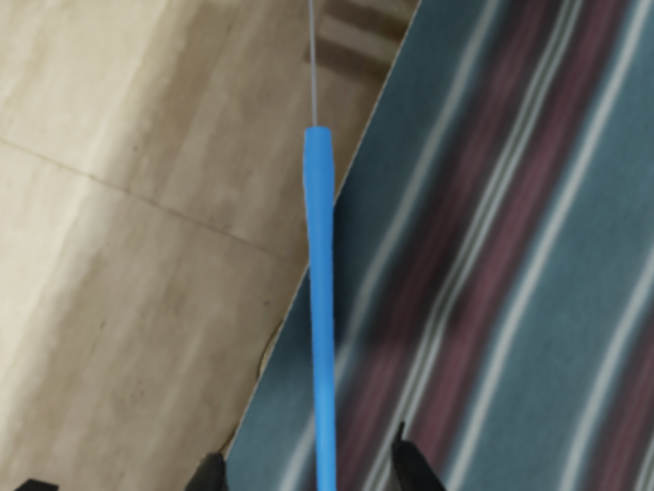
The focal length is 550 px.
how much further back is the spot at pixel (57, 485) compared to the spot at pixel (393, 470)
No need to be exact. That's about 83 centimeters.
Please tell me the depth of the spot at pixel (320, 216) as seen from the camera. No need to be exact. I'd say 15 centimeters.
Work out how far the spot at pixel (216, 482) is from the spot at pixel (57, 485). No need to be exact. That's roughly 101 centimeters.
From the camera, how far is the spot at pixel (216, 482)? No need to be exact. The spot at pixel (216, 482) sits about 9 centimeters away.
Work out how far the spot at pixel (393, 470) is from the spot at pixel (320, 216). No need to be exact. Close to 7 centimeters.
